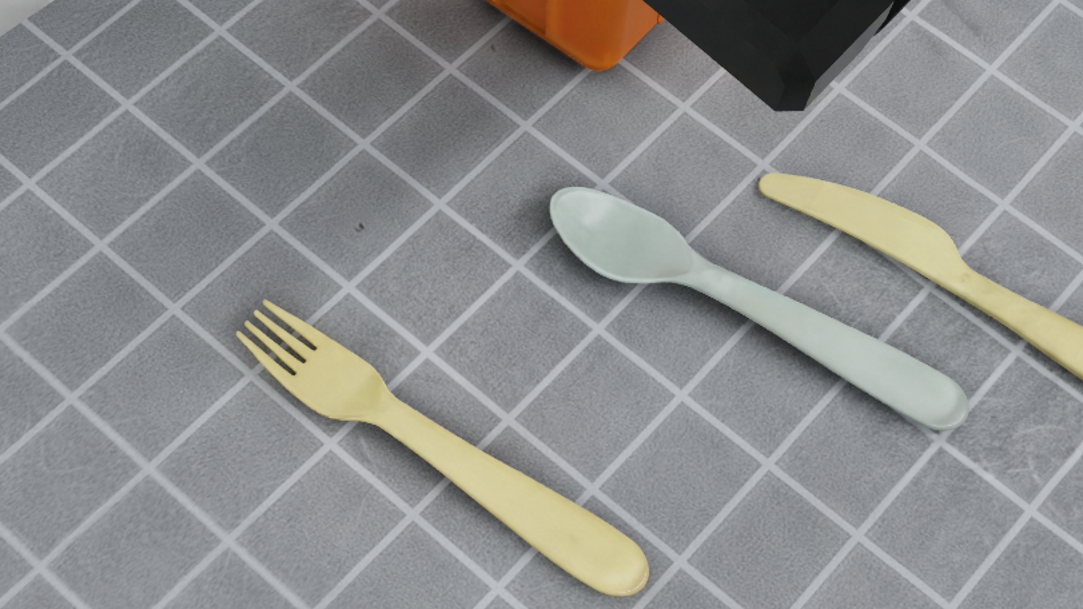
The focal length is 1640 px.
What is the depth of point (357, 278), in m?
0.59
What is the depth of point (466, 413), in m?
0.57
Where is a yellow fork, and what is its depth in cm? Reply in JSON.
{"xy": [536, 505], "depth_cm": 54.6}
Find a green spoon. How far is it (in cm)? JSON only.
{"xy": [629, 241], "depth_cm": 59.6}
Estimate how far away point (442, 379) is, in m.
0.57
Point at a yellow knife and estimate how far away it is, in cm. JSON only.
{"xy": [936, 249], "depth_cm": 59.8}
